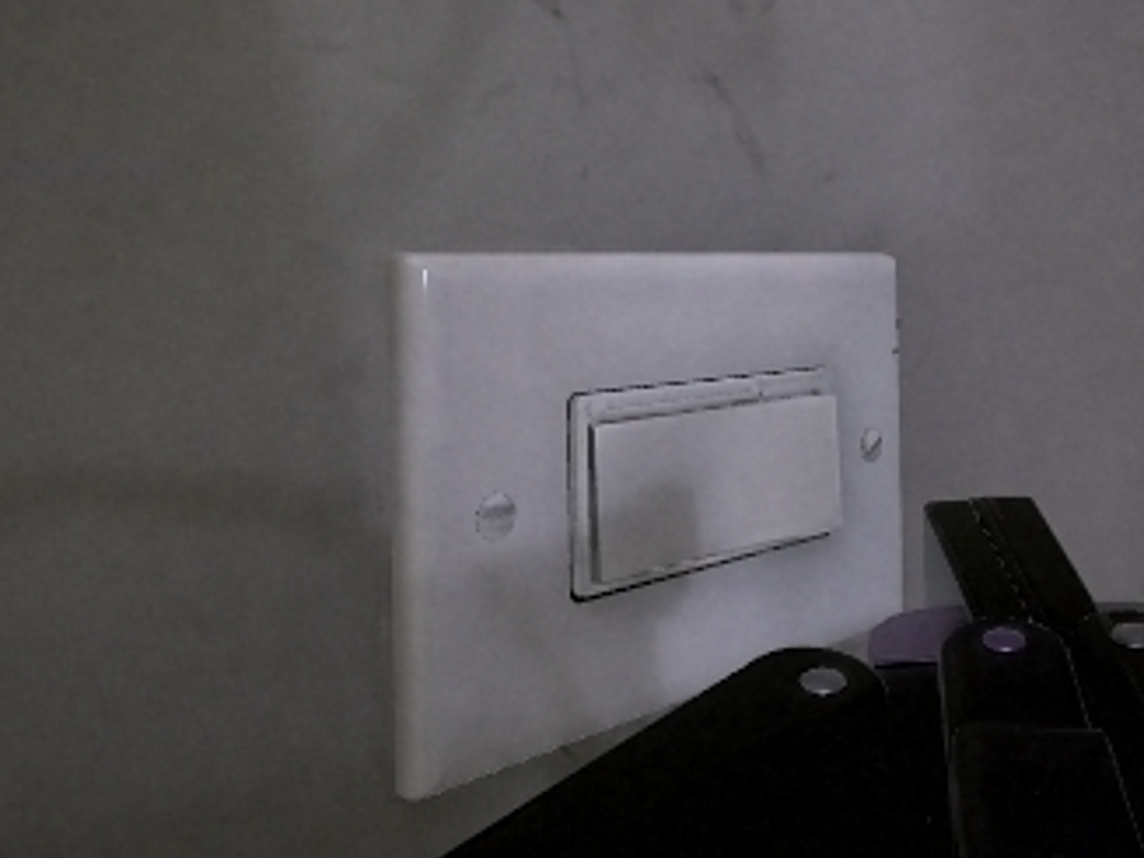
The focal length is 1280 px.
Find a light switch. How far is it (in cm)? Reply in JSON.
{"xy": [697, 320], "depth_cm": 22.7}
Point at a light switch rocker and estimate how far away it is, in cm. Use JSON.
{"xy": [690, 474], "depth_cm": 22.2}
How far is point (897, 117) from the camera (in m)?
0.29
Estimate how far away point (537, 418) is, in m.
0.20
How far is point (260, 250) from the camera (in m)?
0.17
